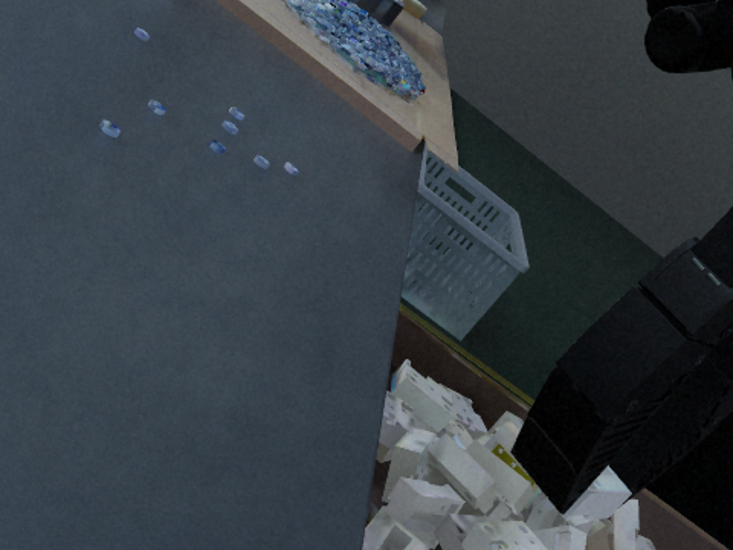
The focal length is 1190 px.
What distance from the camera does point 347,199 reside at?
1.664 feet

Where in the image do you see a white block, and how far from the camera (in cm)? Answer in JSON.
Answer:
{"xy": [603, 494], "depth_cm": 39.1}

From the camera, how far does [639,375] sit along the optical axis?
0.35m

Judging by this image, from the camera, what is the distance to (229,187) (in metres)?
0.42

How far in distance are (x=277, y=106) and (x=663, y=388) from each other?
259 millimetres

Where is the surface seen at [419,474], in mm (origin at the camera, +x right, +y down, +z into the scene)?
(25, 93, 557)

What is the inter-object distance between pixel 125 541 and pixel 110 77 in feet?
0.79

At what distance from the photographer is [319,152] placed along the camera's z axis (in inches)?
21.22

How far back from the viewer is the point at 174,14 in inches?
22.18

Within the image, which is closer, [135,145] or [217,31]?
[135,145]

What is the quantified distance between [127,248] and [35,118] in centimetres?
5.9

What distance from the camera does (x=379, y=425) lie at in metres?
0.34

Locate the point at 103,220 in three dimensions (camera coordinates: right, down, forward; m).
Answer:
(-0.071, -0.015, 0.332)

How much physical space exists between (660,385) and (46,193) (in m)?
0.19

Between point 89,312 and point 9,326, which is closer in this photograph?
point 9,326

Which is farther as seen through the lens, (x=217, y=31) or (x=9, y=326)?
(x=217, y=31)

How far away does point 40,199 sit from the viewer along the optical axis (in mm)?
318

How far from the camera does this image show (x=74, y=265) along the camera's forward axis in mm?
301
